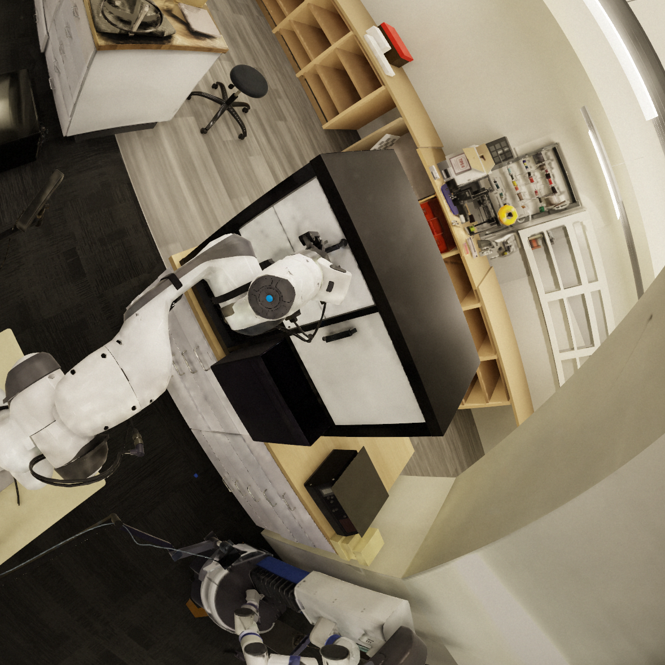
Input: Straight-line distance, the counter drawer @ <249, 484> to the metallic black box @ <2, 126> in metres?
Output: 2.33 metres
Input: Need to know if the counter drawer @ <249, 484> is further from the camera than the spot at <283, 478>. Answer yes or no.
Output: Yes
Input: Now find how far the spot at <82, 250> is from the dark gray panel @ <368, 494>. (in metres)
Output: 1.98 metres
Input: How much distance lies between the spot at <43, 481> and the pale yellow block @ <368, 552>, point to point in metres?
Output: 1.52 metres
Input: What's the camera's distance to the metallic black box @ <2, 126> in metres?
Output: 1.10 metres
